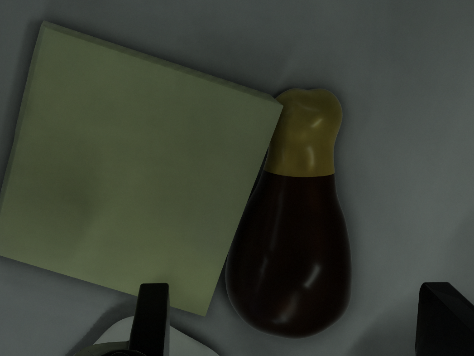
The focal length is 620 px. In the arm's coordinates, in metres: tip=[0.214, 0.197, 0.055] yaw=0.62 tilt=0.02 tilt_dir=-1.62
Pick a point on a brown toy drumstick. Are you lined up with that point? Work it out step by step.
Brown toy drumstick: at (288, 284)
Going straight down, the gripper lands at: (270, 249)
Gap right in the image ≈ 0.005 m
Gap up in the image ≈ -0.010 m
Image right, in the arm's axes = (cos(yaw), sin(yaw)) = (cos(0.62), sin(0.62)) = (0.814, 0.581)
Image up, in the arm's axes = (-sin(yaw), cos(yaw)) = (-0.581, 0.814)
Move = gap right * image right + gap up * image up = 0.005 * (0.814, 0.581) + (-0.010) * (-0.581, 0.814) = (0.010, -0.005) m
New position = tip + move = (0.214, 0.197) + (0.010, -0.005) = (0.224, 0.192) m
Length of the move = sqrt(0.010^2 + (-0.005)^2) = 0.011 m
Lined up (within 0.02 m)? 0.011 < 0.02, so yes
